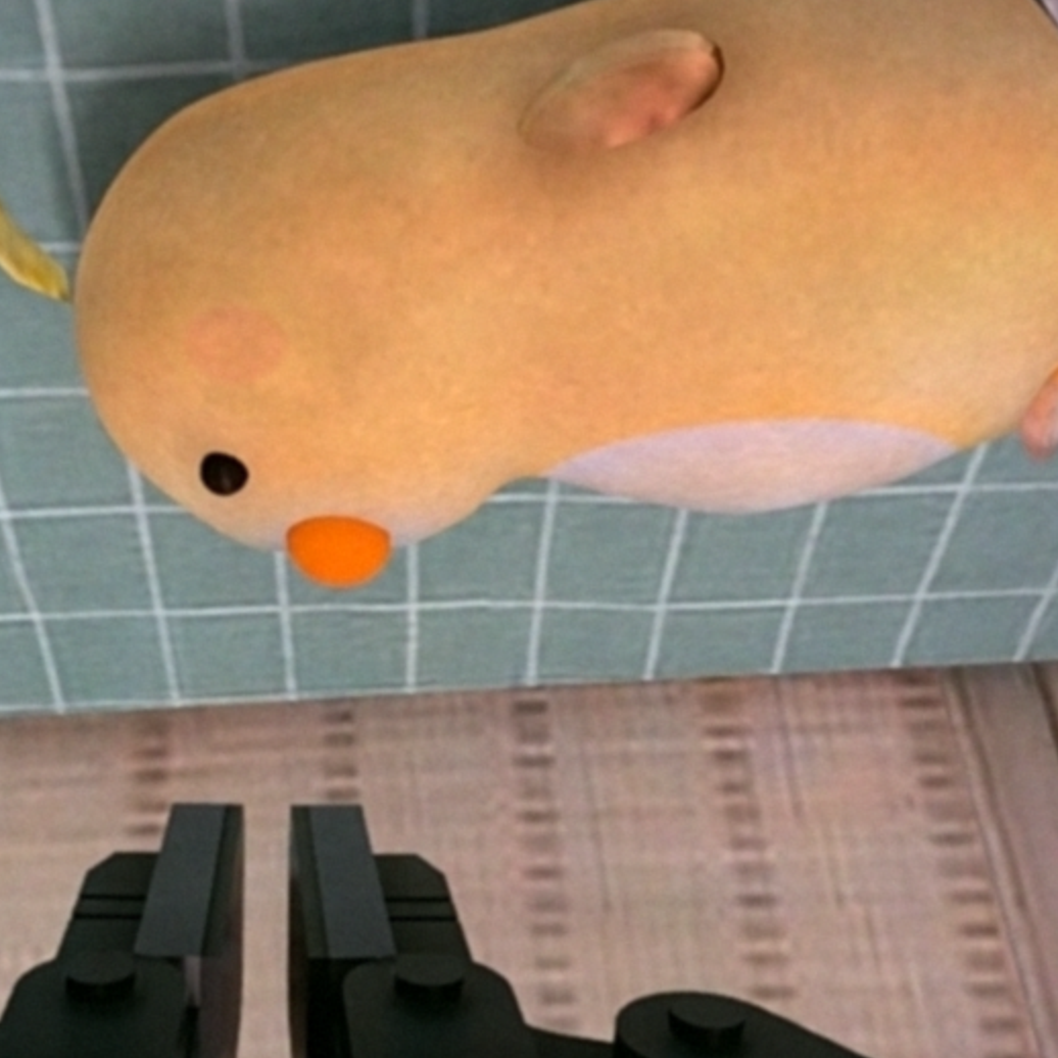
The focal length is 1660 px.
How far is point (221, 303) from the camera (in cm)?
30.4
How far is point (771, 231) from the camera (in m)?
0.284
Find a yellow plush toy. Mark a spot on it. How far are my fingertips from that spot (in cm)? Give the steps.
Where the fingertips would meet: at (265, 928), depth ≈ 15.4 cm
Yellow plush toy: at (850, 274), depth ≈ 28.5 cm
Forward = object depth - fingertip depth = 28.5 - 15.4 = 13.1 cm
Right of the fingertips ≈ 9.5 cm
Down from the fingertips ≈ -8.9 cm
Distance = √(forward² + right² + down²) = √(13.1² + 9.5² + (-8.9)²) = 18.5 cm
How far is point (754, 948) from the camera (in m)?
0.503
